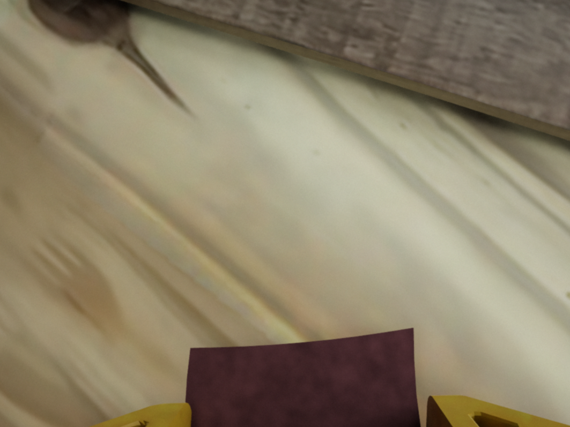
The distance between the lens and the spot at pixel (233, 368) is 0.095 m.
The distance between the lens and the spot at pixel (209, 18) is 0.160 m.
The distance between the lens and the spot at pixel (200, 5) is 0.161 m.
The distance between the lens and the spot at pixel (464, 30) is 0.155 m.
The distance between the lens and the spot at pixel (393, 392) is 0.094 m.
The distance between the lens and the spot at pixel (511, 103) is 0.148 m.
